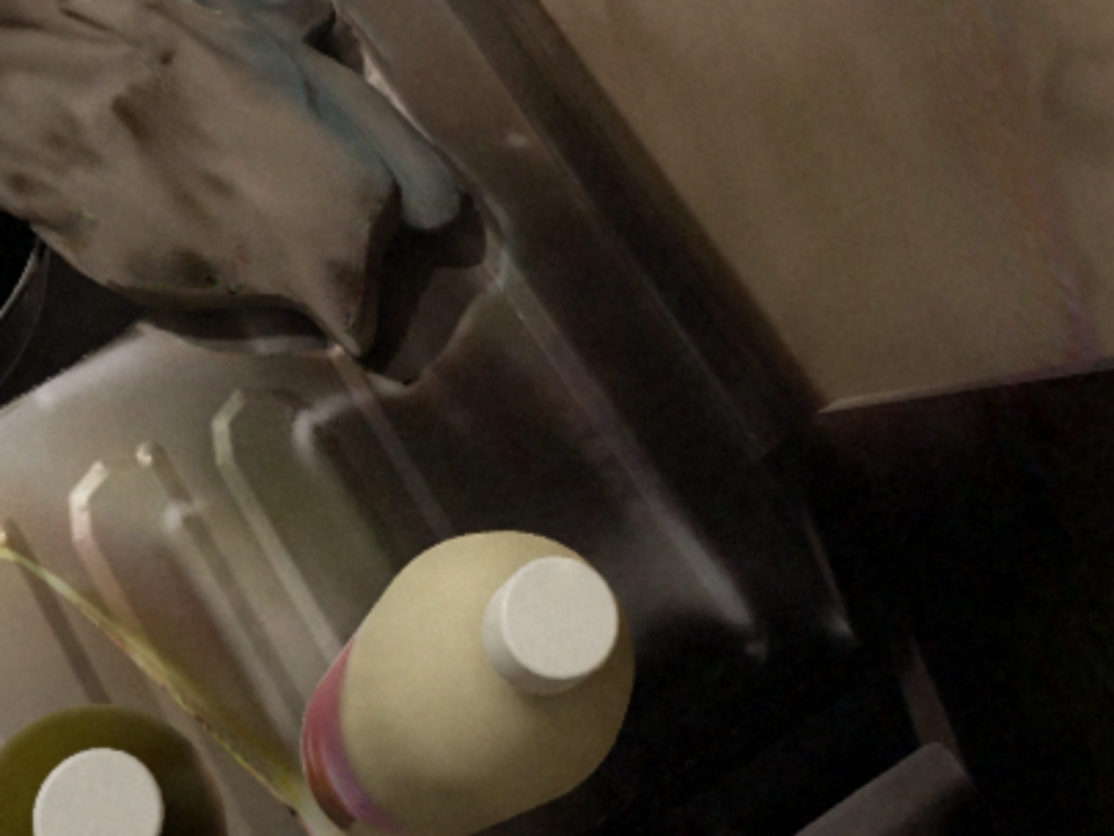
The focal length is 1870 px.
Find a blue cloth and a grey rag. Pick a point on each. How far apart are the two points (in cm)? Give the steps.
Blue cloth: at (430, 188), depth ≈ 77.4 cm
Grey rag: at (152, 141), depth ≈ 73.6 cm
Gap across the image ≈ 11.1 cm
Depth gap = 77.4 - 73.6 = 3.8 cm
Straight-line distance = sqrt(gap across the image^2 + depth gap^2) = sqrt(11.1^2 + 3.8^2) = 11.7 cm
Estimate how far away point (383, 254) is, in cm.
76.9
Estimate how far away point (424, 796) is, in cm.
54.3
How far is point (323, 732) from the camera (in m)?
0.624
